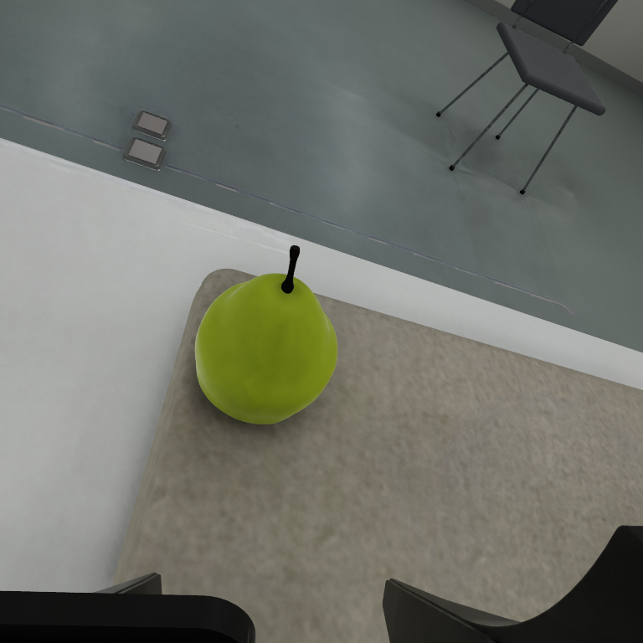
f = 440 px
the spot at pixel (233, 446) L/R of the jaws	Left
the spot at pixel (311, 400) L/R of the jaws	Right
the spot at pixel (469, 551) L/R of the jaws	Right
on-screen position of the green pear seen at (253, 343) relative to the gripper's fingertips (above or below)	Above
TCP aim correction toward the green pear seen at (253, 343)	Left 0.4 in, up 2.5 in
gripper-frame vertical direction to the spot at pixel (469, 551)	Down
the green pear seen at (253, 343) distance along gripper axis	2.4 in
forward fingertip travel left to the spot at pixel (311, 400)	2.8 in
